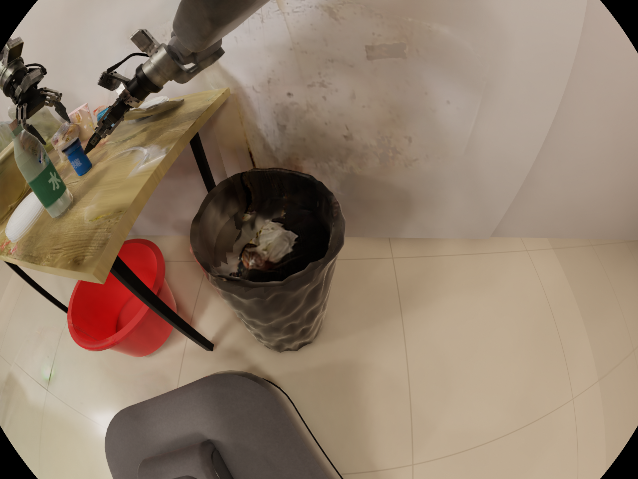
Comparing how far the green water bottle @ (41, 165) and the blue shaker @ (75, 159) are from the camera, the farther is the blue shaker.
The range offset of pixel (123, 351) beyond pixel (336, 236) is 8 cm.
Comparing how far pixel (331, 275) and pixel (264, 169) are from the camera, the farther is pixel (264, 169).
